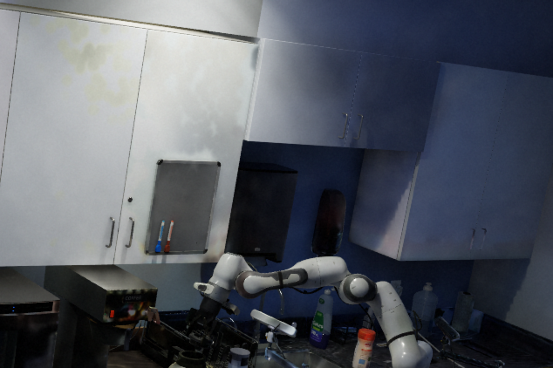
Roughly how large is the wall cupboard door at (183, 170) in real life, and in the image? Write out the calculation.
Real size ≈ 83.4 cm
Edge pixels: (170, 263), (203, 36)
Size in the image = sqrt((203 - 170)^2 + (263 - 36)^2) = 229 px
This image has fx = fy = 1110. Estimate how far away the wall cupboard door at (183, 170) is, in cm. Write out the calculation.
Distance = focal length * real size / size in the image = 1110 * 83.4 / 229 = 404.3 cm
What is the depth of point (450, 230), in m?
4.995
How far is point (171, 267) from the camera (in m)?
4.530
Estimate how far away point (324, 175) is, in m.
4.900
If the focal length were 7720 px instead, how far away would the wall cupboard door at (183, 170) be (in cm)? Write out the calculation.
Distance = focal length * real size / size in the image = 7720 * 83.4 / 229 = 2811.6 cm
